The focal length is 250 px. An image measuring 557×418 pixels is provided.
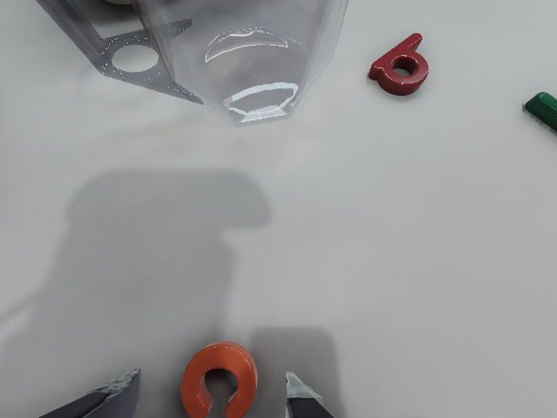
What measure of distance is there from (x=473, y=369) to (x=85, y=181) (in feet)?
0.540

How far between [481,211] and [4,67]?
0.238m

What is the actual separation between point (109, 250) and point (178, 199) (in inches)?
1.29

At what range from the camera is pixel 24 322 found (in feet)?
0.296

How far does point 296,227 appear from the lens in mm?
102

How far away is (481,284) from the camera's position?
9.6 cm

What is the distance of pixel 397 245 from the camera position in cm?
10.0

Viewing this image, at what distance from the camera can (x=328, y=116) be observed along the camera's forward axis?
4.71 inches

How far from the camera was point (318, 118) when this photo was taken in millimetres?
119

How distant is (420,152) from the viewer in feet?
0.373

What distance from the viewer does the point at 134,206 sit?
105mm

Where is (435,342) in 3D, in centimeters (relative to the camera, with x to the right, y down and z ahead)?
(5.5, 4.7, 9.0)

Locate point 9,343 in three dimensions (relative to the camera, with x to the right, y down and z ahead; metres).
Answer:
(-0.095, 0.048, 0.088)

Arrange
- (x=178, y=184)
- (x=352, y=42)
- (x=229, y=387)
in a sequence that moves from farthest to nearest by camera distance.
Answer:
(x=352, y=42) → (x=178, y=184) → (x=229, y=387)

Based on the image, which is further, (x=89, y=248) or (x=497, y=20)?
(x=497, y=20)

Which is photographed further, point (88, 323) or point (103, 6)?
point (103, 6)

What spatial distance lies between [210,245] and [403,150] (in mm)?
93
